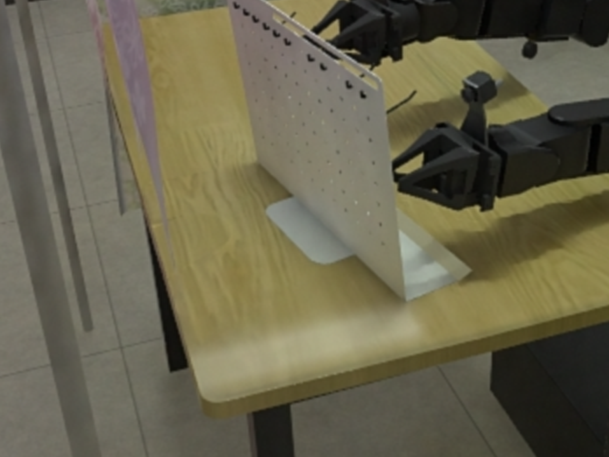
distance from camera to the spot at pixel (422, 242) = 118.2 cm
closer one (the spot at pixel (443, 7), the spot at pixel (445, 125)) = the spot at pixel (445, 125)
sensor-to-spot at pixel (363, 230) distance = 112.6 cm
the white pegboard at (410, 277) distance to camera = 113.2 cm
